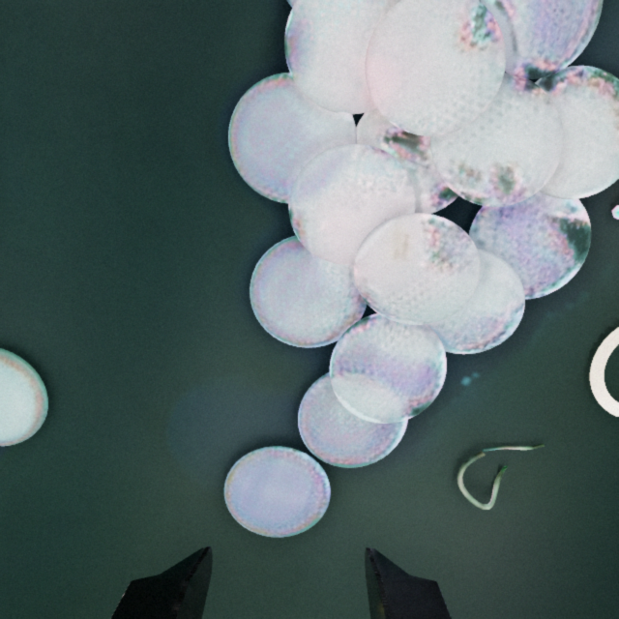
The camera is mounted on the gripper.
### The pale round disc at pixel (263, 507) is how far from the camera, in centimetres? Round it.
I'd estimate 21cm.

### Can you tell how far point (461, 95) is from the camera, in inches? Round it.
About 6in from the camera.

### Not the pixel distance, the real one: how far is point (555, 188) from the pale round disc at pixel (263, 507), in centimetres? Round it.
I'd say 12cm.

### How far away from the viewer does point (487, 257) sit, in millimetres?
That's 179mm.

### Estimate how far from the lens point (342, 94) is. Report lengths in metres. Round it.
0.16m from the camera.

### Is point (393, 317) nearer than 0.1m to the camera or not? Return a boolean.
False

